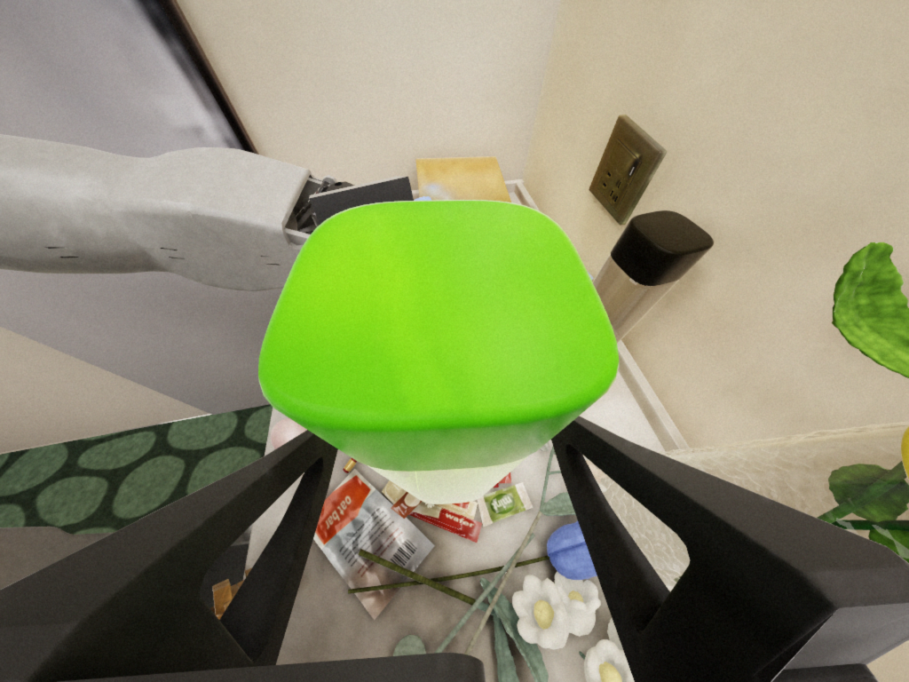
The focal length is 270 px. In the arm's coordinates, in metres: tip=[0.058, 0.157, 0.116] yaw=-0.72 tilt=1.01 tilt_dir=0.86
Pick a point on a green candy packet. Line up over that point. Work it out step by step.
Green candy packet: at (495, 508)
Where the gripper would land: (447, 463)
Offset right in the picture ≈ 0.048 m
Offset up in the picture ≈ -0.028 m
Picture right, in the arm's axes = (cos(yaw), sin(yaw)) = (cos(-0.72), sin(-0.72)) = (0.752, -0.659)
Picture up, in the arm's axes = (-sin(yaw), cos(yaw)) = (0.659, 0.752)
Move = offset right × picture right + offset up × picture up = 0.048 × (0.752, -0.659) + (-0.028) × (0.659, 0.752) = (0.018, -0.053) m
New position = tip + move = (0.058, 0.157) + (0.018, -0.053) = (0.076, 0.104) m
Distance to move = √(0.018² + (-0.053)²) = 0.056 m
Already lined up (within 0.02 m)? 0.056 ≥ 0.02, so no
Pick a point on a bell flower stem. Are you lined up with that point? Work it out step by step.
Bell flower stem: at (562, 502)
Where the gripper would land: (447, 463)
Offset right in the picture ≈ 0.111 m
Offset up in the picture ≈ -0.026 m
Picture right, in the arm's axes = (cos(yaw), sin(yaw)) = (cos(-0.72), sin(-0.72)) = (0.752, -0.659)
Picture up, in the arm's axes = (-sin(yaw), cos(yaw)) = (0.659, 0.752)
Move = offset right × picture right + offset up × picture up = 0.111 × (0.752, -0.659) + (-0.026) × (0.659, 0.752) = (0.066, -0.093) m
New position = tip + move = (0.058, 0.157) + (0.066, -0.093) = (0.124, 0.064) m
Distance to move = √(0.066² + (-0.093)²) = 0.114 m
Lined up (within 0.02 m)? 0.114 ≥ 0.02, so no
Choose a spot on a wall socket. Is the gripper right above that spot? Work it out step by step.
Wall socket: at (627, 148)
Where the gripper would land: (447, 463)
Offset right in the picture ≈ 0.225 m
Offset up in the picture ≈ 0.326 m
Picture right, in the arm's axes = (cos(yaw), sin(yaw)) = (cos(-0.72), sin(-0.72)) = (0.752, -0.659)
Picture up, in the arm's axes = (-sin(yaw), cos(yaw)) = (0.659, 0.752)
Move = offset right × picture right + offset up × picture up = 0.225 × (0.752, -0.659) + 0.326 × (0.659, 0.752) = (0.384, 0.097) m
New position = tip + move = (0.058, 0.157) + (0.384, 0.097) = (0.442, 0.254) m
Distance to move = √(0.384² + 0.097²) = 0.396 m
Lined up (within 0.02 m)? 0.396 ≥ 0.02, so no
